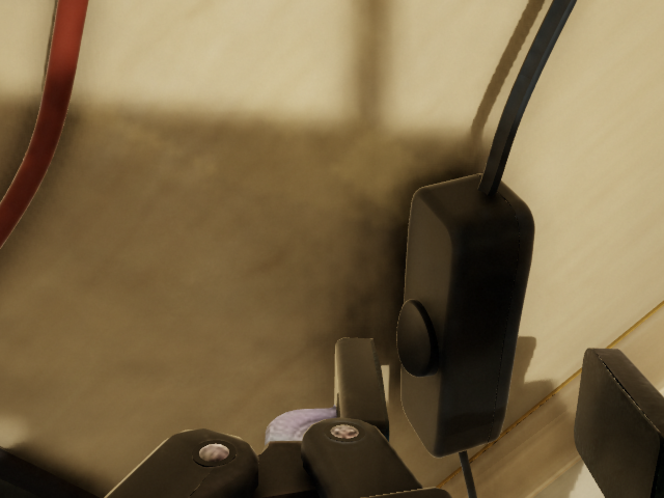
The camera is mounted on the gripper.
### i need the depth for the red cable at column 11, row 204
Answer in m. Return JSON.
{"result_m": 0.112}

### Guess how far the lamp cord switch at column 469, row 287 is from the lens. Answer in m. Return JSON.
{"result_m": 0.141}

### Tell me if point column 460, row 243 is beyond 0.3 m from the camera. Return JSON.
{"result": false}

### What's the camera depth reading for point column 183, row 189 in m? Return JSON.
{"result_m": 0.134}

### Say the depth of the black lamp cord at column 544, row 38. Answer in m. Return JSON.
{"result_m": 0.132}

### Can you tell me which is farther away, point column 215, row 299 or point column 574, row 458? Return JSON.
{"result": "point column 574, row 458"}

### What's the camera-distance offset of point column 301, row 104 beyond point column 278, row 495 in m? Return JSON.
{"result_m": 0.020}

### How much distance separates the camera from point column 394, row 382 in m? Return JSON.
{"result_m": 0.180}

